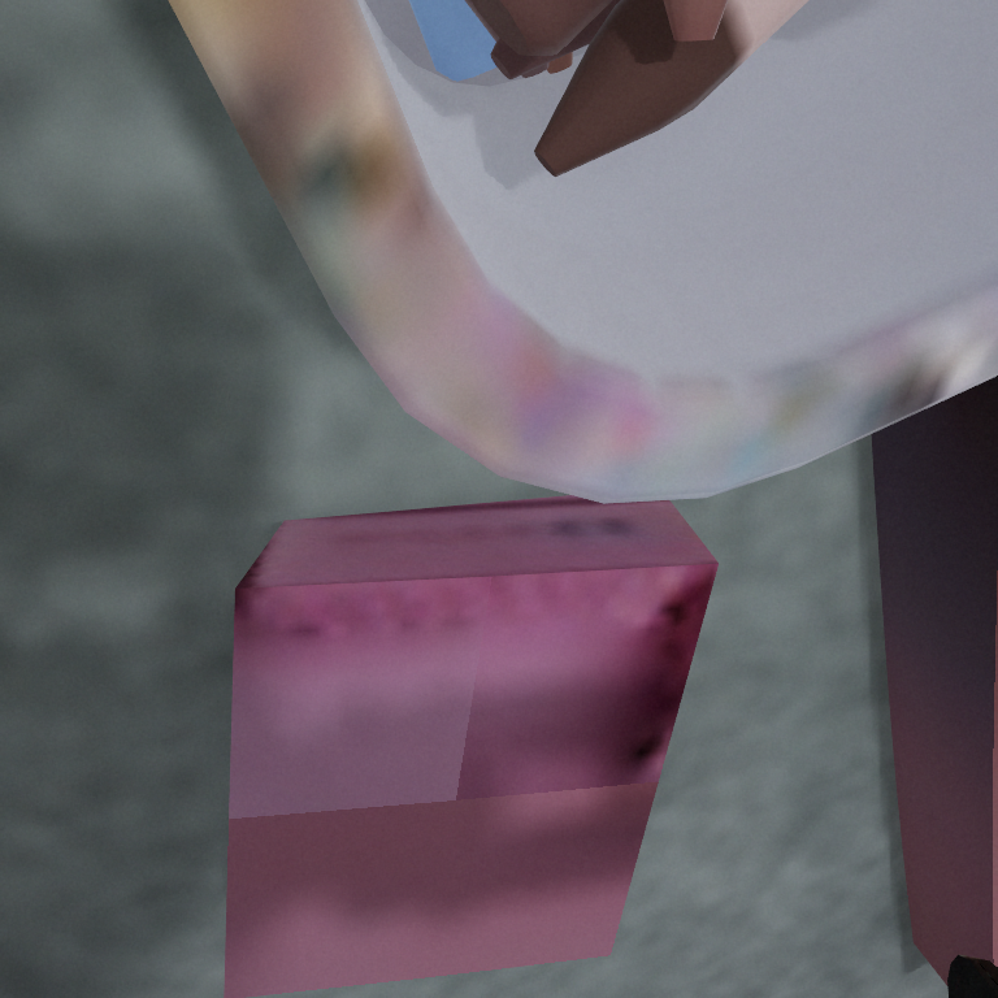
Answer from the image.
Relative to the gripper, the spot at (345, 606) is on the left.
